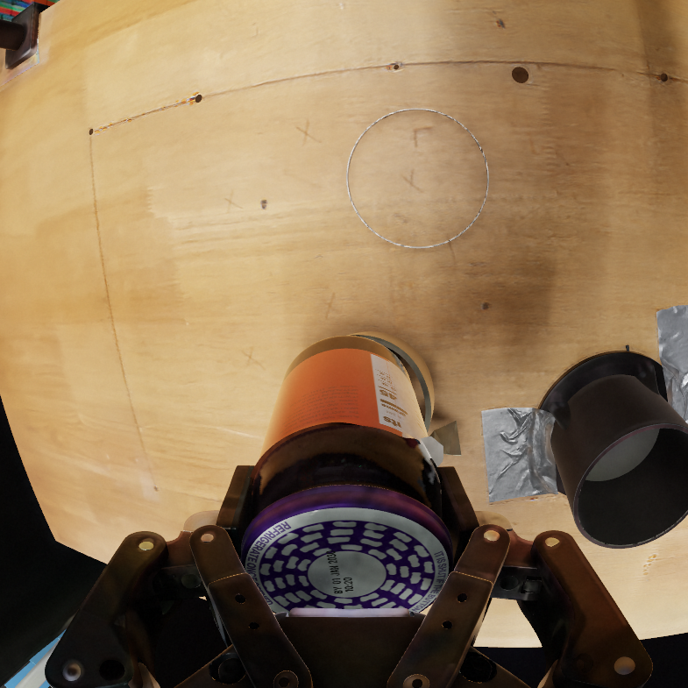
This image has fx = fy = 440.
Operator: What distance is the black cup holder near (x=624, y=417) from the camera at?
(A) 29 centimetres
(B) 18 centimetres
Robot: B
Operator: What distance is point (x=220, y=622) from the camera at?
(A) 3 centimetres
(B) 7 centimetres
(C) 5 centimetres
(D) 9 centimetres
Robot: D
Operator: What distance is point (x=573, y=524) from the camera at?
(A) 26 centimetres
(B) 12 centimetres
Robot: A
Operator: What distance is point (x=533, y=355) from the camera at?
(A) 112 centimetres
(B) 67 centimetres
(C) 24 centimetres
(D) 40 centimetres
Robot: C
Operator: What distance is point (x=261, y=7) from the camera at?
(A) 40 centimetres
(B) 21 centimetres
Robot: B
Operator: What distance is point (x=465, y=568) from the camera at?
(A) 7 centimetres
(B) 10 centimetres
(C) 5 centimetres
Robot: B
